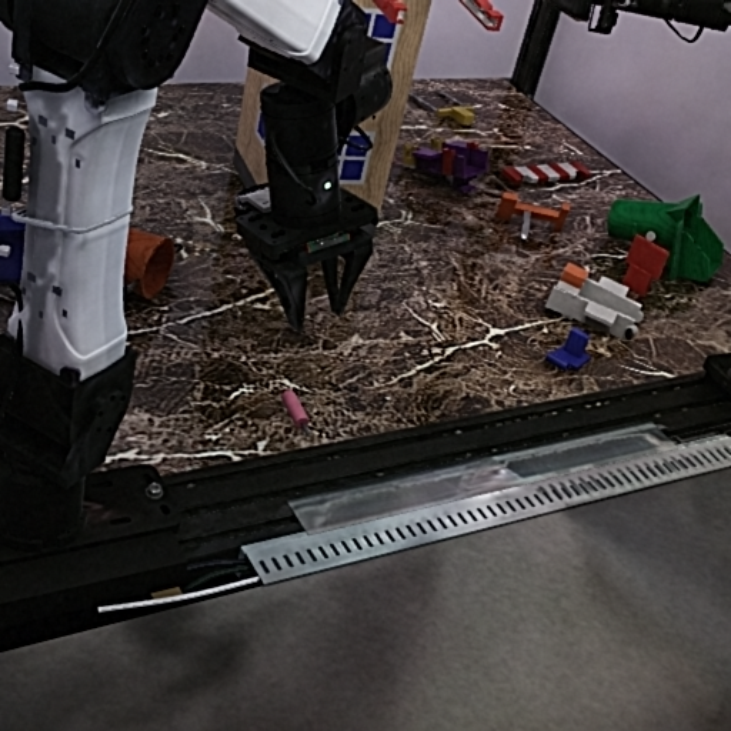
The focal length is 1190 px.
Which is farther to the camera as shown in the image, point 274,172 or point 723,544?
point 723,544

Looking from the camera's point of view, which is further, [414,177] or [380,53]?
[414,177]

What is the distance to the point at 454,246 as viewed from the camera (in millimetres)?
1349

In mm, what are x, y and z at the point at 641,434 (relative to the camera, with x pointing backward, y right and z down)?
(-1123, 261, 66)

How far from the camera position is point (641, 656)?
0.89 meters

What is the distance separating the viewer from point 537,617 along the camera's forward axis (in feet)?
2.96

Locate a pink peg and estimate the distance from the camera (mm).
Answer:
(293, 403), 1033 mm

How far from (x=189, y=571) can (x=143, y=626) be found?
0.207 feet

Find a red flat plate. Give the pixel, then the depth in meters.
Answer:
(648, 267), 1.329 meters

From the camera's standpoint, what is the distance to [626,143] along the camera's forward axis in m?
1.71

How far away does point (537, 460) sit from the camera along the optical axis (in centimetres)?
105.8

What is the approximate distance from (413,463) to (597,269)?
0.46m

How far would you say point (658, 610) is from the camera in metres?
0.93

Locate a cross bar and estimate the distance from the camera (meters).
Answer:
(524,172), 1.530 meters

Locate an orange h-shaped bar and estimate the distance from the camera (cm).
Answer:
(531, 212), 140.5 cm

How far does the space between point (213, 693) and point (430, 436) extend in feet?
1.18

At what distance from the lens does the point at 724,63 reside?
5.027ft

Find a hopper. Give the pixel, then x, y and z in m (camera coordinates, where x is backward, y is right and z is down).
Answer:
(694, 259), at (-1.379, 0.382, -0.124)

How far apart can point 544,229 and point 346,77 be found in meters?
0.60

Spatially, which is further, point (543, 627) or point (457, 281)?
point (457, 281)

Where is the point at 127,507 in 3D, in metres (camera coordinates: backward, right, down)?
(-0.869, -0.174, 0.104)

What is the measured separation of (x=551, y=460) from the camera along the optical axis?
1.06 meters
